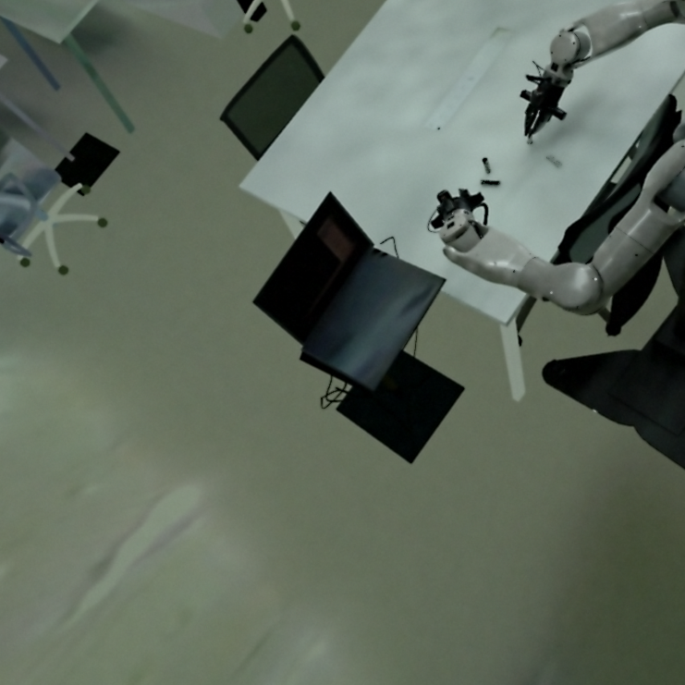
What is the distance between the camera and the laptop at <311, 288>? 1.71 metres
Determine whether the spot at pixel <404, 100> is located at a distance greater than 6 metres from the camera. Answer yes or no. no
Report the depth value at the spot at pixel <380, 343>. 1.70 metres
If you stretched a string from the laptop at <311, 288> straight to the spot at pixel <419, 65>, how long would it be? 1.07 metres
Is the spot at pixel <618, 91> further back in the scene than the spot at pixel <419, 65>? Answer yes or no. no
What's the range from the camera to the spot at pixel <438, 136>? 2.10 metres
